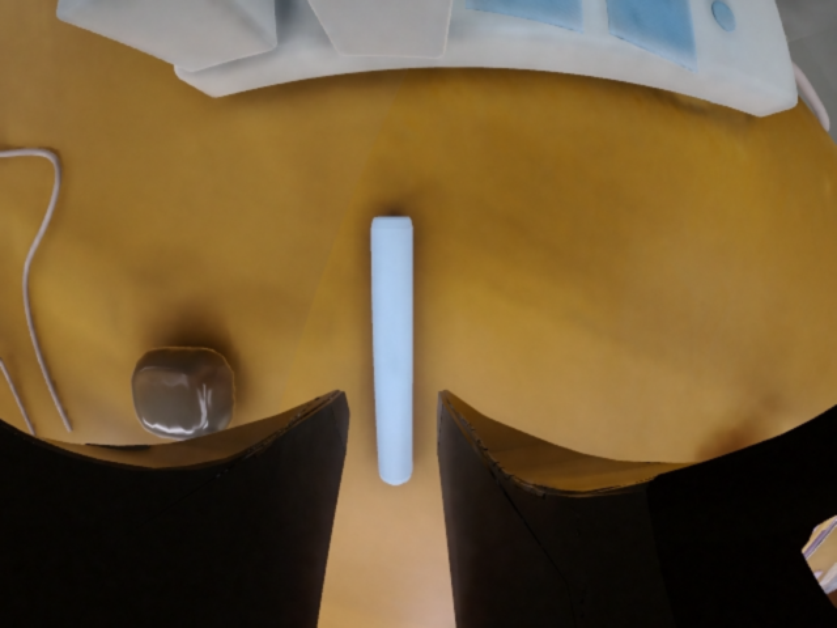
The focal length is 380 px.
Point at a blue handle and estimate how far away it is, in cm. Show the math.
Position in the image: (395, 304)
Edge pixels: (373, 351), (411, 351)
Apparent size = 411 - 373 = 38 px
Real size ~ 1.3 cm
Distance = focal length * real size / apparent size = 380 * 1.3 / 38 = 13.0 cm
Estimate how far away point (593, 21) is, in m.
0.08
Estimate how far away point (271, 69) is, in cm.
9.6
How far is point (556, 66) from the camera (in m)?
0.10
